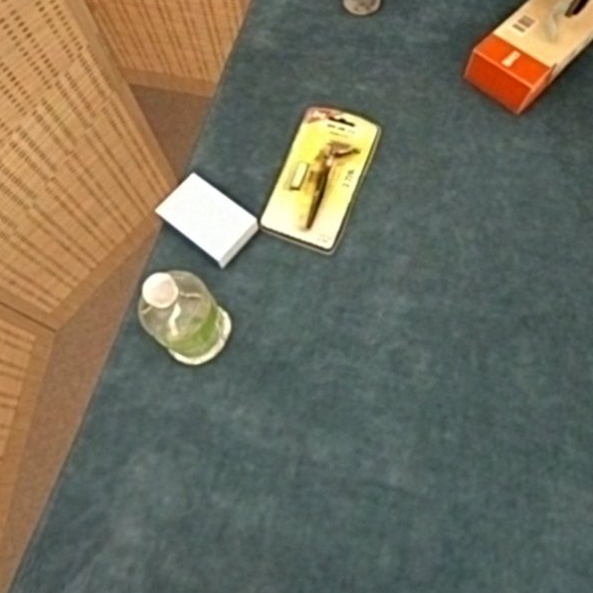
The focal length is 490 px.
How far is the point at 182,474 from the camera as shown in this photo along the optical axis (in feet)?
1.661

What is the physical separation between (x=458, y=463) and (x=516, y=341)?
5.46 inches

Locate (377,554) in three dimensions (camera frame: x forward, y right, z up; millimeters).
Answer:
(482, 72, -222)

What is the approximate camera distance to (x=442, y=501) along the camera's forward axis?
0.492 metres

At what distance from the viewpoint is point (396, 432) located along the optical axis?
1.672ft

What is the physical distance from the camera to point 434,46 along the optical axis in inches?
25.49

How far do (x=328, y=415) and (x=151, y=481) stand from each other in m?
0.184

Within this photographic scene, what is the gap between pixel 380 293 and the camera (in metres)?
0.550

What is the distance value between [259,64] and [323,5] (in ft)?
0.478

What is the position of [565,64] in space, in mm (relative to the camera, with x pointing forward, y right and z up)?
(622, 361, 319)

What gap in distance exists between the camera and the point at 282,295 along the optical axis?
55.3 centimetres

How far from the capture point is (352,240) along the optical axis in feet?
1.867

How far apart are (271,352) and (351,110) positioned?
334 millimetres

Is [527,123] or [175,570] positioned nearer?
[175,570]

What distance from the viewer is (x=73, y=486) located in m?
0.507

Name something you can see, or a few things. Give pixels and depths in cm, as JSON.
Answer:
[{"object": "razor", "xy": [304, 195], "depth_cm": 58.4}]

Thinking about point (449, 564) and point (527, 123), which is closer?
point (449, 564)
